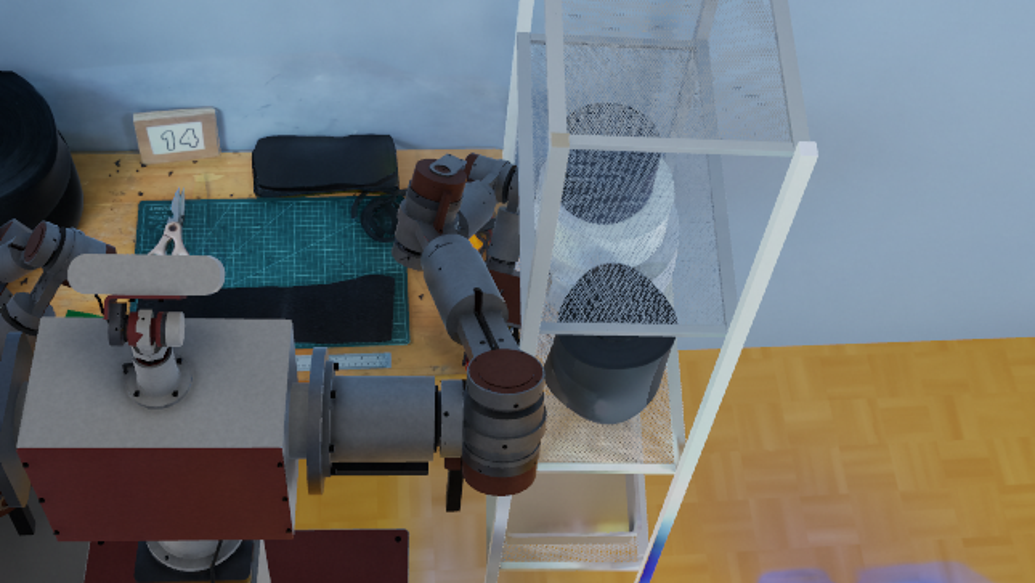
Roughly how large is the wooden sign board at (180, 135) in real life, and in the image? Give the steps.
True size ≈ 13.6 cm
Opposite edges: (136, 139), (218, 133)
Size in the image = √((218 − 136)² + (139 − 133)²) = 82 px
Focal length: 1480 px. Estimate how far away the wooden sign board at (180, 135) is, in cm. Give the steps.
Distance from the camera = focal length × true size ÷ size in the image = 1480 × 13.6 ÷ 82 = 245.5 cm
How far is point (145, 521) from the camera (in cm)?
178.1
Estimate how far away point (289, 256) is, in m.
2.53
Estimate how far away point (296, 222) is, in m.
2.57
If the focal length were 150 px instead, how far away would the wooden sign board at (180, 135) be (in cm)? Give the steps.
Distance from the camera = focal length × true size ÷ size in the image = 150 × 13.6 ÷ 82 = 24.9 cm
